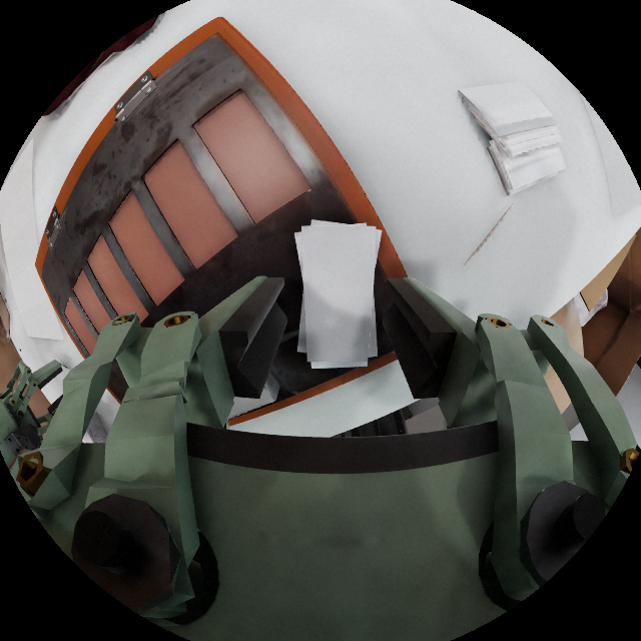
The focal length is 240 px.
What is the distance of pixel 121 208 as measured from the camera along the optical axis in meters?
0.110

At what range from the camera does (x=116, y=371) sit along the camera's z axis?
16.7 cm

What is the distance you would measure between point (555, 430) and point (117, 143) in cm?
22.5

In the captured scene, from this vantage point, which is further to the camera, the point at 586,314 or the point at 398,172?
the point at 586,314

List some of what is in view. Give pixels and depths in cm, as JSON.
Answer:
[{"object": "white rectangular card", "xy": [334, 304], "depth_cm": 12.1}, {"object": "translucent plastic sheet", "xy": [51, 329], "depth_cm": 17.2}]

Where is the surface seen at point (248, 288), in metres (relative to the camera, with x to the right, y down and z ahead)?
(-0.025, -0.011, 0.081)

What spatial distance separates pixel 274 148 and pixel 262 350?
101 millimetres

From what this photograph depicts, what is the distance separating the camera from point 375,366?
0.495 feet

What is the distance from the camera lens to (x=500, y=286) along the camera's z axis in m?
0.137

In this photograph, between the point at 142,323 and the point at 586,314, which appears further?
the point at 586,314

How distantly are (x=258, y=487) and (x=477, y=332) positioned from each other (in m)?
0.051

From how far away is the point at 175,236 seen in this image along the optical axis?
11.8 centimetres

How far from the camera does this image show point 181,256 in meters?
0.122

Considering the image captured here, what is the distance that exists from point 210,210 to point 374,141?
10.0 centimetres

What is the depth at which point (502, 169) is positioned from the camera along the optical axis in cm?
10.0

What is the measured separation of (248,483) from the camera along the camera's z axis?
0.020 m

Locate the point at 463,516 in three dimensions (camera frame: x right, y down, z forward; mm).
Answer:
(14, 19, 14)

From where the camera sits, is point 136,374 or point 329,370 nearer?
point 136,374
